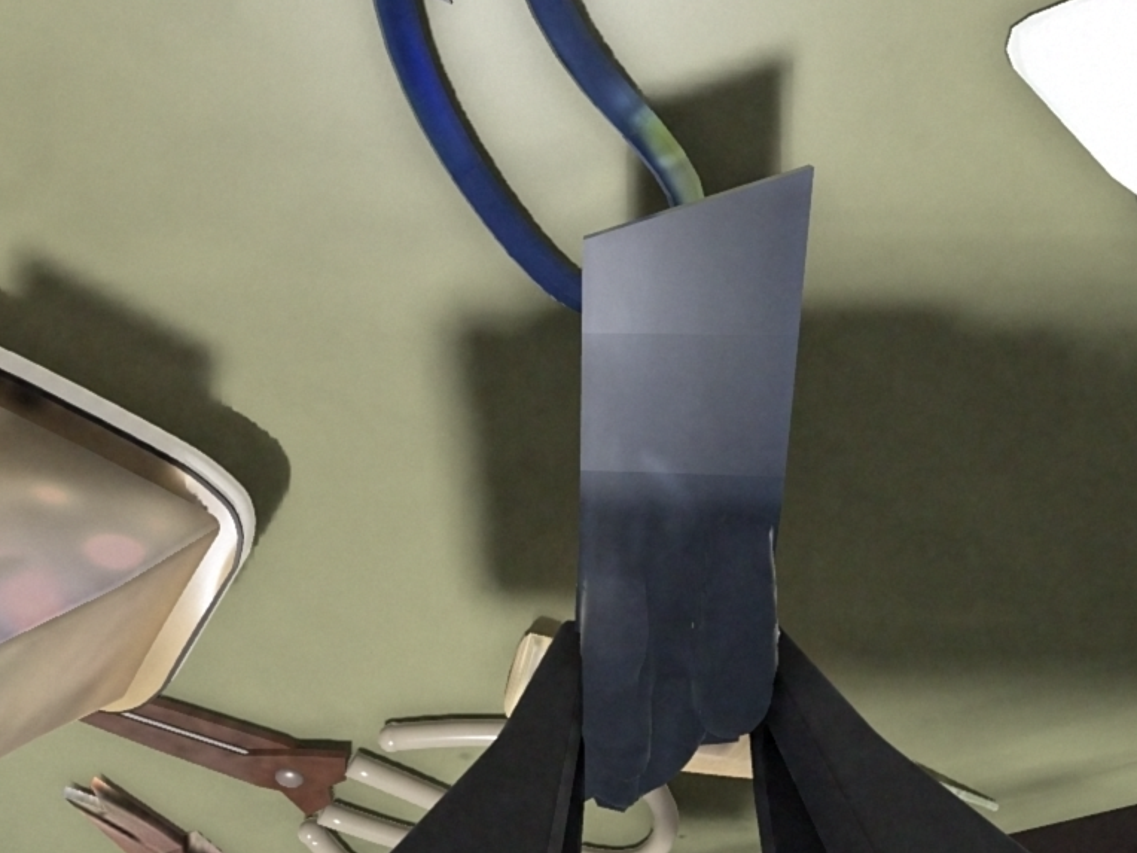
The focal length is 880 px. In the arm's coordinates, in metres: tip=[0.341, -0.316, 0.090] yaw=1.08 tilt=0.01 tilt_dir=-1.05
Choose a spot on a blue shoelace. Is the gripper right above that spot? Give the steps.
Blue shoelace: pixel (408, 40)
Spot straight below the gripper: (652, 414)
Error right in the picture ~ -0.039 m
Error up in the picture ~ 0.070 m
Picture right, in the arm's axes = (cos(yaw), sin(yaw)) = (cos(1.08), sin(1.08)) = (0.471, 0.882)
Picture up, in the arm's axes = (-sin(yaw), cos(yaw)) = (-0.882, 0.471)
Move = error right * picture right + error up * picture up = -0.039 * (0.471, 0.882) + 0.070 * (-0.882, 0.471) = (-0.080, -0.001) m
Target = tip + move = (0.341, -0.316) + (-0.080, -0.001) = (0.261, -0.317) m
Length of the move = sqrt((-0.080)**2 + (-0.001)**2) = 0.080 m
Lined up (within 0.02 m)? 0.080 >= 0.02, so no
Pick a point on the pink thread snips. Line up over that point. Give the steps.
Pink thread snips: pixel (151, 838)
Spot straight below the gripper: (652, 414)
Error right in the picture ~ -0.151 m
Error up in the picture ~ -0.150 m
Picture right, in the arm's axes = (cos(yaw), sin(yaw)) = (cos(1.08), sin(1.08)) = (0.471, 0.882)
Picture up, in the arm's axes = (-sin(yaw), cos(yaw)) = (-0.882, 0.471)
Move = error right * picture right + error up * picture up = -0.151 * (0.471, 0.882) + (-0.150) * (-0.882, 0.471) = (0.061, -0.204) m
Target = tip + move = (0.341, -0.316) + (0.061, -0.204) = (0.402, -0.520) m
Length of the move = sqrt(0.061**2 + (-0.204)**2) = 0.213 m
Lined up before moving (within 0.02 m)? 0.213 >= 0.02, so no
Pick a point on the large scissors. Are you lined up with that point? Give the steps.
Large scissors: pixel (283, 756)
Spot straight below the gripper: (652, 414)
Error right in the picture ~ -0.099 m
Error up in the picture ~ -0.106 m
Picture right, in the arm's axes = (cos(yaw), sin(yaw)) = (cos(1.08), sin(1.08)) = (0.471, 0.882)
Picture up, in the arm's axes = (-sin(yaw), cos(yaw)) = (-0.882, 0.471)
Move = error right * picture right + error up * picture up = -0.099 * (0.471, 0.882) + (-0.106) * (-0.882, 0.471) = (0.047, -0.137) m
Target = tip + move = (0.341, -0.316) + (0.047, -0.137) = (0.388, -0.453) m
Length of the move = sqrt(0.047**2 + (-0.137)**2) = 0.145 m
Lined up (within 0.02 m)? 0.145 >= 0.02, so no
